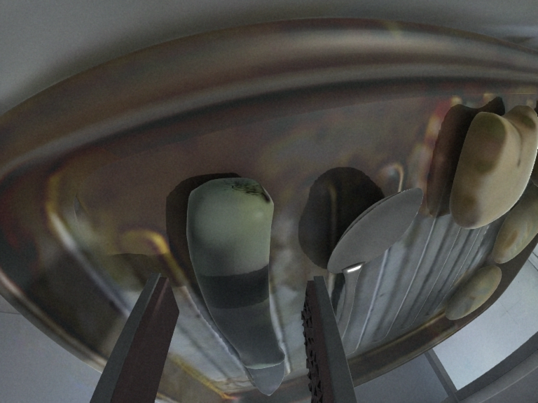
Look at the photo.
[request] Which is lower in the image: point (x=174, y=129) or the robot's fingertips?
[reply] The robot's fingertips
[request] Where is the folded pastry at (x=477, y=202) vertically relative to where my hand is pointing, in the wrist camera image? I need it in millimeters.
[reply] Up 24mm
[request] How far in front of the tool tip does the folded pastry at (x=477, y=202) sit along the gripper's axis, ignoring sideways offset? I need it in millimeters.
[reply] 27mm
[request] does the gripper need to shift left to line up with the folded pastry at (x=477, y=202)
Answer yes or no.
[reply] No
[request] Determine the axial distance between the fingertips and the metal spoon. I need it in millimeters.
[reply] 38mm
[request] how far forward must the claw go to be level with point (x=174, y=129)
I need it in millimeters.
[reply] 12mm
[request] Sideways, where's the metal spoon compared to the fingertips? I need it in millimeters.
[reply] Right 54mm
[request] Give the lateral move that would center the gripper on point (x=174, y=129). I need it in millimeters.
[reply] Left 17mm
